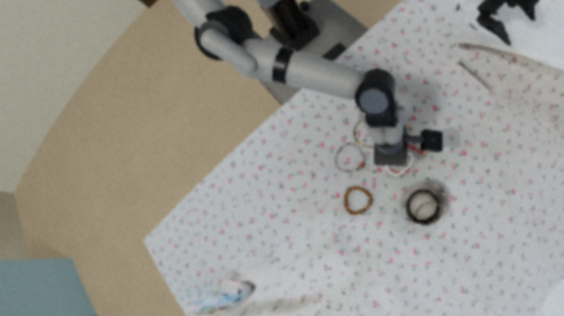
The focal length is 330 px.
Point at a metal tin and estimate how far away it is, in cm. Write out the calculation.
Position in the image: (441, 200)
Endpoints: (400, 203), (445, 203)
Size in the image = 445 − 400 = 45 px
Physical size ≈ 10.7 cm
Depth = focal length × physical size ÷ size in the image = 330 × 10.7 ÷ 45 = 78.5 cm
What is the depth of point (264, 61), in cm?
50.3
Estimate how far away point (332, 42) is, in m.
1.221
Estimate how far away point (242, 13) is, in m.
0.502
